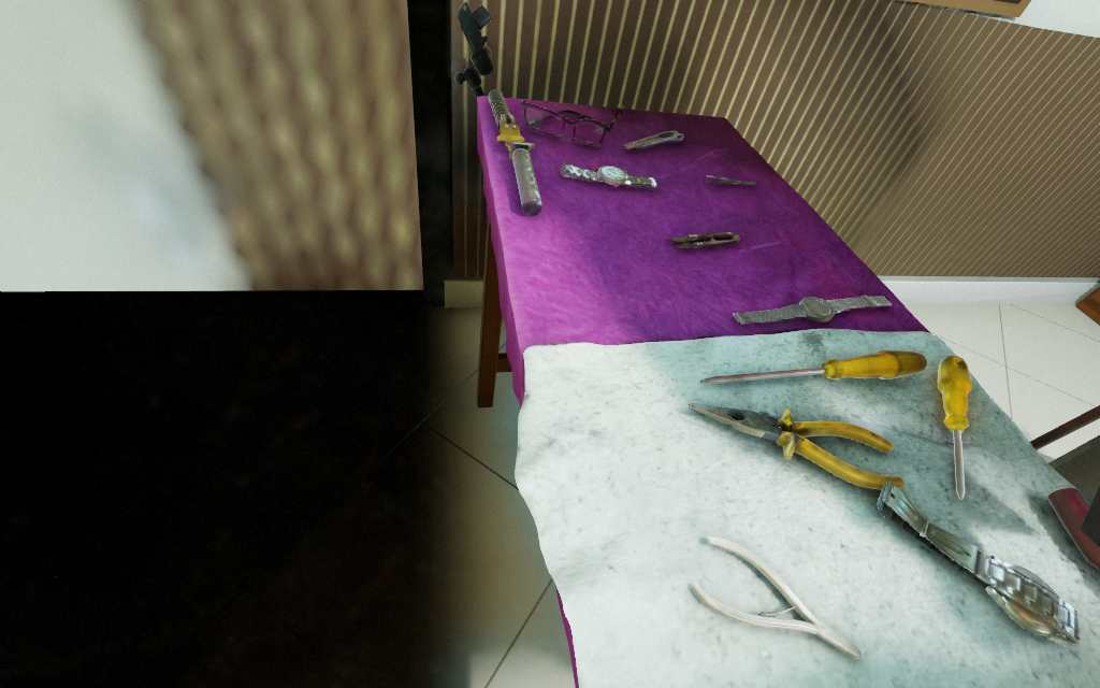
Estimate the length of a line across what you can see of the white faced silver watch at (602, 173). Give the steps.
Actual size ≈ 12.3 cm
Edge pixels: (562, 166), (656, 184)
Size in pixels = √((656 − 562)² + (184 − 166)²) = 96 px
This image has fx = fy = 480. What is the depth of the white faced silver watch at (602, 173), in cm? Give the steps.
Depth = focal length × actual size ÷ size in pixels = 480 × 12.3 ÷ 96 = 61.5 cm
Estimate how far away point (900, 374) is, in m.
0.43
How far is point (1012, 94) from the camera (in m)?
1.28
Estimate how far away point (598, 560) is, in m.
0.29
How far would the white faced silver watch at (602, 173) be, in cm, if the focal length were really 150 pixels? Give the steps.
Depth = focal length × actual size ÷ size in pixels = 150 × 12.3 ÷ 96 = 19.2 cm
